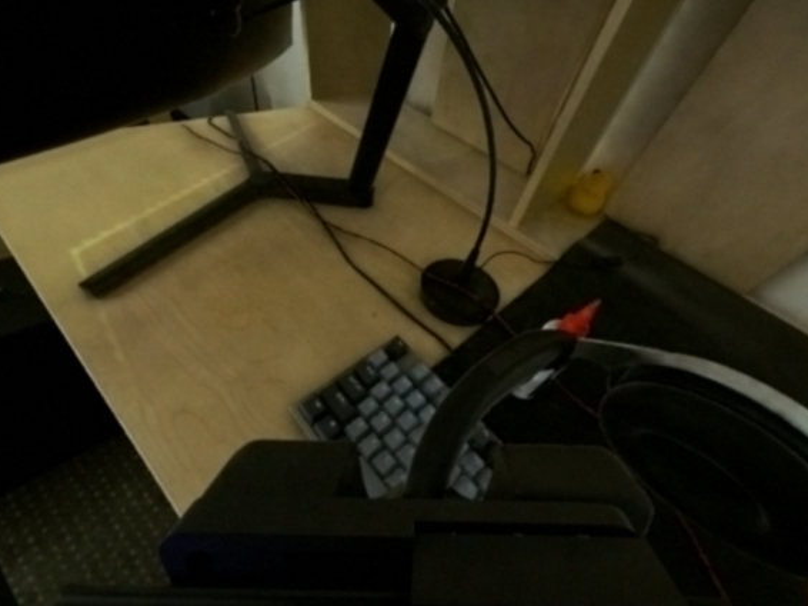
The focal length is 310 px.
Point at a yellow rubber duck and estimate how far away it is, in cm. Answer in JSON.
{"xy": [576, 195], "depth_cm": 64.1}
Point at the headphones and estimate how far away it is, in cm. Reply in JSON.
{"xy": [778, 450], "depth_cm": 11.8}
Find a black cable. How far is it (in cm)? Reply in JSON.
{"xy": [267, 6], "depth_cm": 37.3}
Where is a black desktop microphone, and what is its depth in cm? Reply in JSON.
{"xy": [447, 272], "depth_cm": 44.6}
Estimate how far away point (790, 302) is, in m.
0.581
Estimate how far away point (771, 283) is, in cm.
58.5
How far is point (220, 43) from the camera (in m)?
0.375
